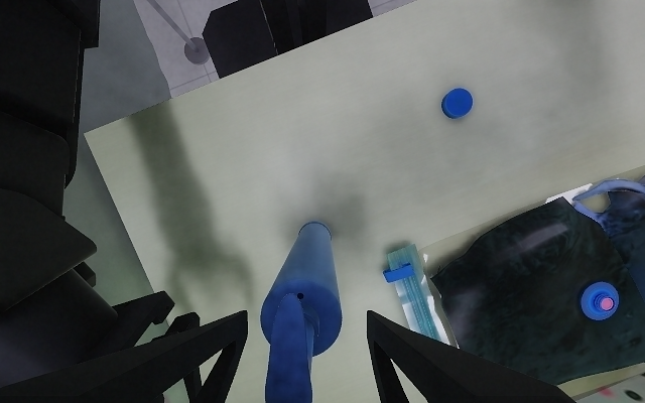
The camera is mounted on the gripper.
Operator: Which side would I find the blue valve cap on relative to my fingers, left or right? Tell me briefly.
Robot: Right!
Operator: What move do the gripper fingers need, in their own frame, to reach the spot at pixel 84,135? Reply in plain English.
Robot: 12.8 inches to the left, 5.7 inches up and 7.4 inches forward in the gripper frame.
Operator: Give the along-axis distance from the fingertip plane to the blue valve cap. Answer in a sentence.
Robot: It's 6.6 inches.
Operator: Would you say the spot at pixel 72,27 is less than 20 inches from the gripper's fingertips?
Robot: Yes.
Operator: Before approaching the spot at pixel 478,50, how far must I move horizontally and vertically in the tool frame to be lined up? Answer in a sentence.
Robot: To line the gripper up with the spot at pixel 478,50 in its own frame, it should move 8.4 inches to the right and 9.9 inches up.
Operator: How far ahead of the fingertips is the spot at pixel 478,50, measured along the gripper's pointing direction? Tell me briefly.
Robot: Approx. 6.9 inches.
